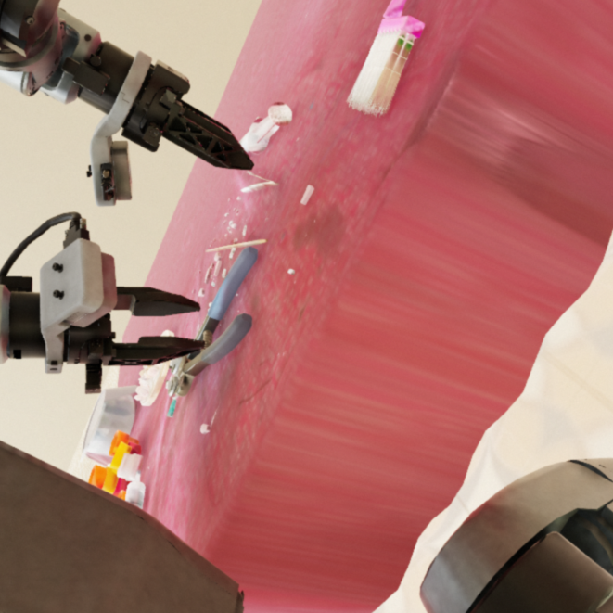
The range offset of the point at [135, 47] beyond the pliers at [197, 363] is 0.99m.
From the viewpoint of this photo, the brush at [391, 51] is 0.41m away.
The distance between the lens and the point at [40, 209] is 1.64m.
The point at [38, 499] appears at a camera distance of 0.31m.
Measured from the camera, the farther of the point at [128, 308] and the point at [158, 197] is the point at [158, 197].
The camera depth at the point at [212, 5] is 1.61m.
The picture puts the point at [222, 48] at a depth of 1.64m.
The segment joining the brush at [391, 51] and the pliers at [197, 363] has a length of 0.32m.
